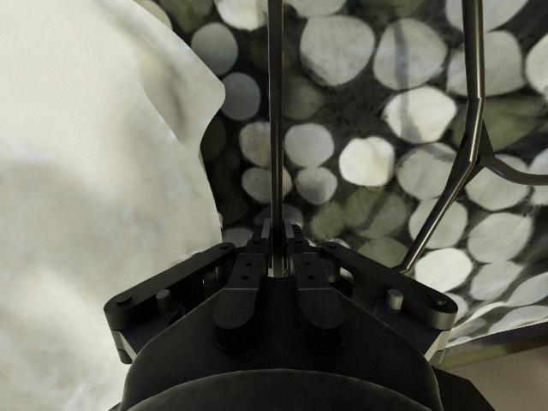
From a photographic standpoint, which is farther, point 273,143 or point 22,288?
point 22,288

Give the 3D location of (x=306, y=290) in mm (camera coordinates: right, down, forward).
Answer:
(11, 29, 65)

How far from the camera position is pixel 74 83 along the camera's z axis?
0.438 ft

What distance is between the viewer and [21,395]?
229mm

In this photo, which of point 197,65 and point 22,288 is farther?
point 22,288

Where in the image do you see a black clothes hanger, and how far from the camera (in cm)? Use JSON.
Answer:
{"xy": [475, 155], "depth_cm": 11.9}

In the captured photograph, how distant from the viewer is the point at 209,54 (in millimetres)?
151

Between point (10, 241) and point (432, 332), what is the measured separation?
12.67 inches

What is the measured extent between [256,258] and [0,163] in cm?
23.2

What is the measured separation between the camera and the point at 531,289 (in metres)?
0.23

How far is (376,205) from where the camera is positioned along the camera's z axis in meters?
0.19

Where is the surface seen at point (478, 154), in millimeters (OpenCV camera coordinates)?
(127, -32, 121)

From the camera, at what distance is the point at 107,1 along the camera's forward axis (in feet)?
0.39

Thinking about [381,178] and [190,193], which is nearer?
[190,193]

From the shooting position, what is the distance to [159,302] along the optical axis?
2.90 inches

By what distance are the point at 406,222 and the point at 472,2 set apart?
15.3 cm

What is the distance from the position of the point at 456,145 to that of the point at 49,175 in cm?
34.6

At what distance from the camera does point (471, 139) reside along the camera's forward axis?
0.12 metres
